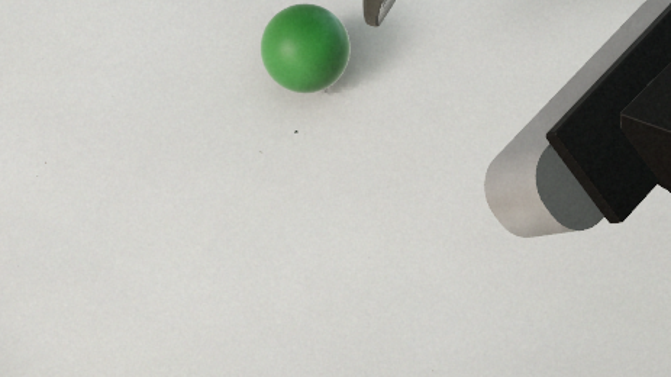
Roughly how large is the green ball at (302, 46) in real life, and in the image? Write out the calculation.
Physical size ≈ 4.4 cm
Opposite edges: (273, 17), (337, 80)
Size in the image = √((337 − 273)² + (80 − 17)²) = 90 px
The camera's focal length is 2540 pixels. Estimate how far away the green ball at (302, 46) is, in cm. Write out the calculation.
Depth = focal length × physical size ÷ size in the image = 2540 × 4.4 ÷ 90 = 124.2 cm
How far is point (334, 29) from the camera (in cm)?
122.8
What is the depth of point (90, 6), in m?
1.31
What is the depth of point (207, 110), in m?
1.25
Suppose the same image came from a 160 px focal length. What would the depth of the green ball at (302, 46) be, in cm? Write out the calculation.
Depth = focal length × physical size ÷ size in the image = 160 × 4.4 ÷ 90 = 7.8 cm
